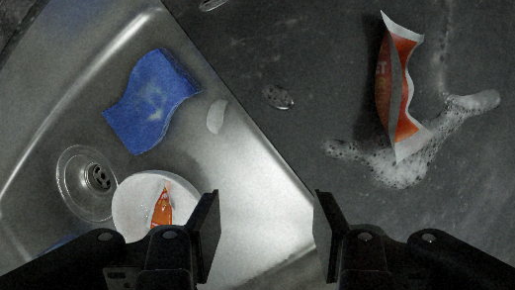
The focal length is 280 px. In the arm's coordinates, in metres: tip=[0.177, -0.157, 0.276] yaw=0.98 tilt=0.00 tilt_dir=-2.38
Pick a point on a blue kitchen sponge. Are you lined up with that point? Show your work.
Blue kitchen sponge: at (144, 107)
Spot straight below the gripper: (268, 135)
Offset right in the image: about -0.138 m
Offset up in the image: about 0.032 m
Image right, in the arm's axes = (cos(yaw), sin(yaw)) = (cos(0.98), sin(0.98)) = (0.557, 0.830)
Image up, in the arm's axes = (-sin(yaw), cos(yaw)) = (-0.830, 0.557)
Move = offset right * image right + offset up * image up = -0.138 * (0.557, 0.830) + 0.032 * (-0.830, 0.557) = (-0.103, -0.097) m
Goal = tip + move = (0.177, -0.157) + (-0.103, -0.097) = (0.074, -0.254) m
Distance to move = sqrt((-0.103)^2 + (-0.097)^2) = 0.141 m
Lined up (within 0.02 m)? 0.141 >= 0.02, so no
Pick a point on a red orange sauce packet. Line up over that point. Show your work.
Red orange sauce packet: at (404, 43)
Spot straight below the gripper: (268, 135)
Offset right in the image: about 0.084 m
Offset up in the image: about 0.083 m
Image right, in the arm's axes = (cos(yaw), sin(yaw)) = (cos(0.98), sin(0.98)) = (0.557, 0.830)
Image up, in the arm's axes = (-sin(yaw), cos(yaw)) = (-0.830, 0.557)
Move = offset right * image right + offset up * image up = 0.084 * (0.557, 0.830) + 0.083 * (-0.830, 0.557) = (-0.022, 0.116) m
Goal = tip + move = (0.177, -0.157) + (-0.022, 0.116) = (0.155, -0.041) m
Distance to move = sqrt((-0.022)^2 + 0.116^2) = 0.118 m
Lined up to begin with (within 0.02 m)? 0.118 >= 0.02, so no
